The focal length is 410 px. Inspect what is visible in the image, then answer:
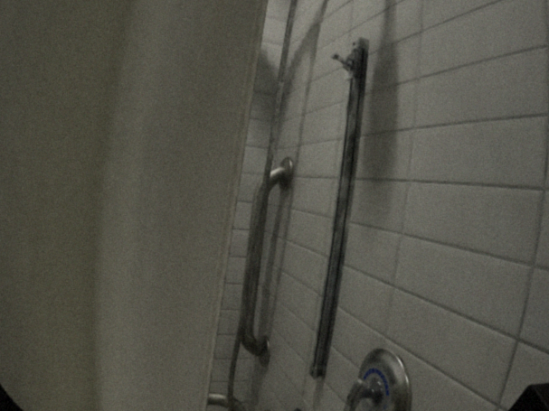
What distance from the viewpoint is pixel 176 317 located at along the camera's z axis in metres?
0.181

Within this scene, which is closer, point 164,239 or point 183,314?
point 183,314

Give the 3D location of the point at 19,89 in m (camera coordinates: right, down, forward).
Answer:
(-0.094, -0.045, 0.129)

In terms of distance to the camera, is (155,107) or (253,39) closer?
(253,39)

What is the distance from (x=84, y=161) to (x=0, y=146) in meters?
0.060

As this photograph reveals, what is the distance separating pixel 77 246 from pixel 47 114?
69 mm

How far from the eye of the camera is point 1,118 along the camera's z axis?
0.122 meters

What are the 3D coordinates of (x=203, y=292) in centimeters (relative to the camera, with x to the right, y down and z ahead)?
(-2.7, 3.3, 15.1)

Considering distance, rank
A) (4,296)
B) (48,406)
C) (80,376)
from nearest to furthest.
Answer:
(4,296)
(48,406)
(80,376)

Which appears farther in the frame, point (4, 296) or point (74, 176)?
point (74, 176)

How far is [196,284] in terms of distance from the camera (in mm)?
159

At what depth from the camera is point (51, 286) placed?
16.4 centimetres

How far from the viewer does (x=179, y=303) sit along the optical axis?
179 mm

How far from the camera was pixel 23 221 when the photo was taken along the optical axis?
0.141 m

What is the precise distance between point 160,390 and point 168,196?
105 millimetres

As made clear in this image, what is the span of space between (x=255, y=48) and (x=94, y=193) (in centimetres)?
11.6

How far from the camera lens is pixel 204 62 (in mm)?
186

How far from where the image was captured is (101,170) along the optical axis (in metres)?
0.198

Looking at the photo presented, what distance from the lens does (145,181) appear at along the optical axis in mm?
211

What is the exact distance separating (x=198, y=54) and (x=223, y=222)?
104 millimetres

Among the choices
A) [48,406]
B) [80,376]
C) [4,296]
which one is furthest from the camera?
[80,376]

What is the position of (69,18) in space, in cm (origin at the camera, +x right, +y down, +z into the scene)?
(-8.6, -8.1, 14.9)

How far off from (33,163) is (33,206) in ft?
0.056
